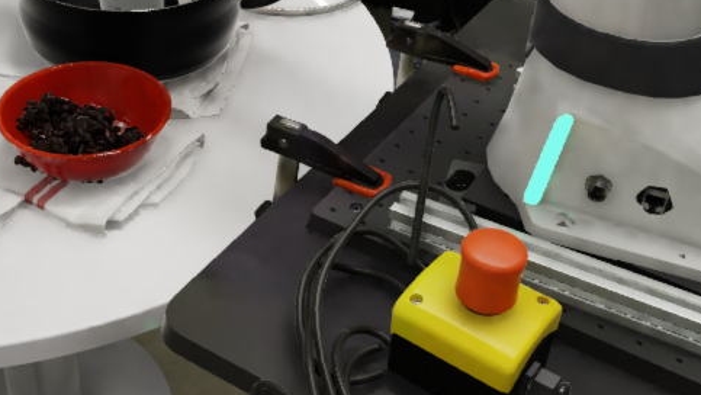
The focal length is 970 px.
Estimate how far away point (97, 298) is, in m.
0.791
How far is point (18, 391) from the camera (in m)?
1.379
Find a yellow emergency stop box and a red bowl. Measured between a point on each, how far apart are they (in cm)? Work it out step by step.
Yellow emergency stop box: at (505, 373), depth ≈ 53.9 cm
Red bowl: at (135, 96), depth ≈ 96.2 cm
Difference in the image plane ≈ 33.2 cm
Depth difference = 96.2 - 53.9 = 42.3 cm
Total distance = √(difference in the image plane² + depth difference²) = √(33.2² + 42.3²) = 53.8 cm
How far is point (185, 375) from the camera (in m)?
1.621
